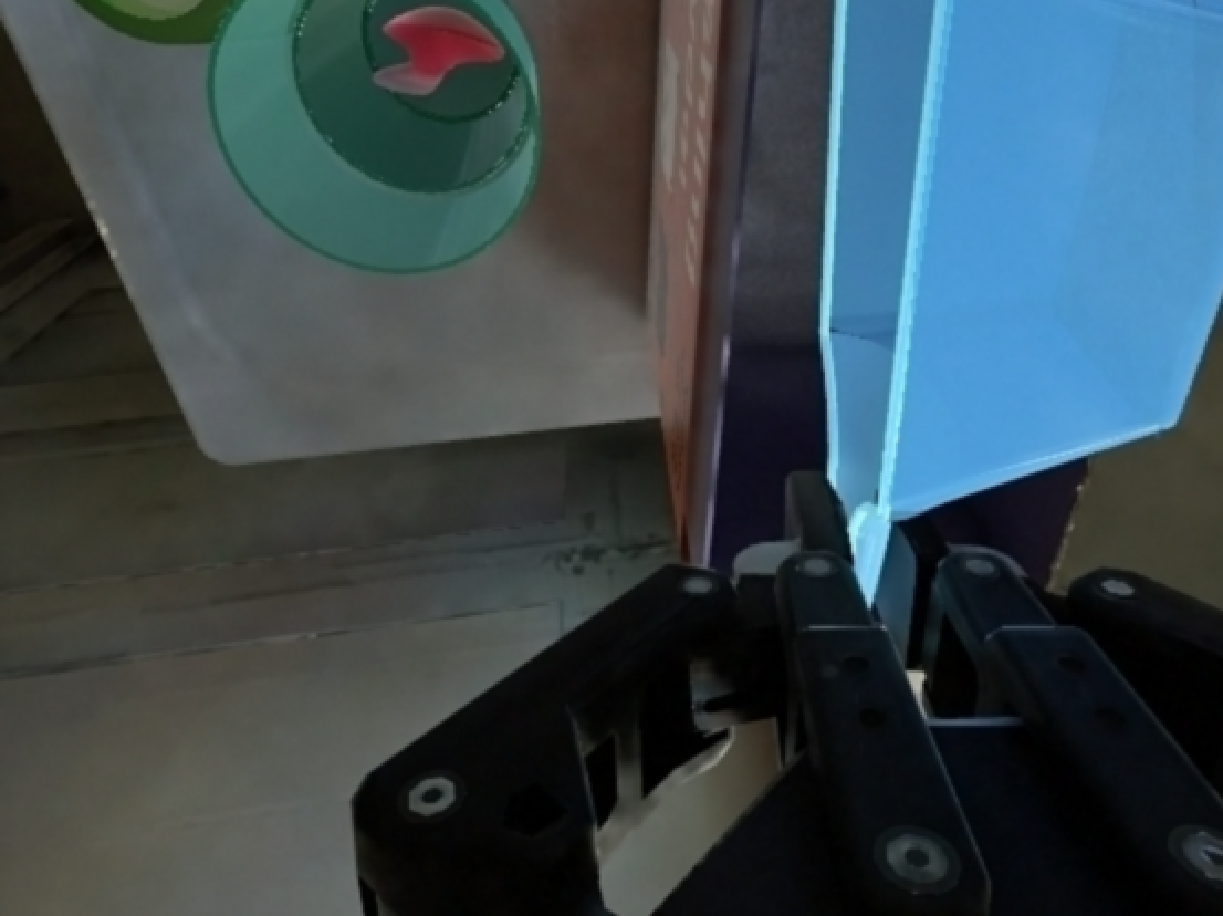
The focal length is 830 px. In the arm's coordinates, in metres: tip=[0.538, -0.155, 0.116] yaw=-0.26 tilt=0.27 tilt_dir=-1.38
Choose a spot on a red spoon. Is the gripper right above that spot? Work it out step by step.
Red spoon: at (432, 34)
Spot straight below the gripper: (704, 197)
Gap right in the picture ≈ -0.092 m
Gap up in the picture ≈ 0.071 m
Picture right, in the arm's axes = (cos(yaw), sin(yaw)) = (cos(-0.26), sin(-0.26)) = (0.966, -0.257)
Picture up, in the arm's axes = (-sin(yaw), cos(yaw)) = (0.257, 0.966)
Move = gap right * picture right + gap up * picture up = -0.092 * (0.966, -0.257) + 0.071 * (0.257, 0.966) = (-0.071, 0.092) m
New position = tip + move = (0.538, -0.155) + (-0.071, 0.092) = (0.467, -0.063) m
Length of the move = sqrt((-0.071)^2 + 0.092^2) = 0.116 m
Lined up (within 0.02 m)? 0.116 >= 0.02, so no
